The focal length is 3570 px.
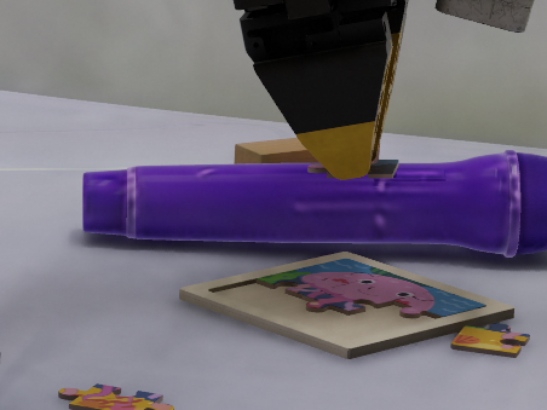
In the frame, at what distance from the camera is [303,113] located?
1582 mm

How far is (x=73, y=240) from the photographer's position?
5.595 feet

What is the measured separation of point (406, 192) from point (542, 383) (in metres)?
0.192

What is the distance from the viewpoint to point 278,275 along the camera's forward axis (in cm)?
164.7

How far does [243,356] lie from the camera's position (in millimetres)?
1545

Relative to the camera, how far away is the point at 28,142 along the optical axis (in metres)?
1.881

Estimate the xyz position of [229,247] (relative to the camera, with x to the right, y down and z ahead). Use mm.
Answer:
(-21, 20, 1708)

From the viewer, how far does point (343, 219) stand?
1.696 meters

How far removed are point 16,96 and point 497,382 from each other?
0.525m

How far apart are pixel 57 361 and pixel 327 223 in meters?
0.217

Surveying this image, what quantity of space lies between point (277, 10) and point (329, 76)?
1.73 inches

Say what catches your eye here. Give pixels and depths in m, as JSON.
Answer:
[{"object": "purple toy microphone", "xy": [519, 215], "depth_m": 1.692}]

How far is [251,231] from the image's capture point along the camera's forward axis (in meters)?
1.698

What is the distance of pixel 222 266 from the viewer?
5.499ft

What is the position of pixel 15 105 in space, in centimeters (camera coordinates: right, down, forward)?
(-14.1, -5.4, 195.5)
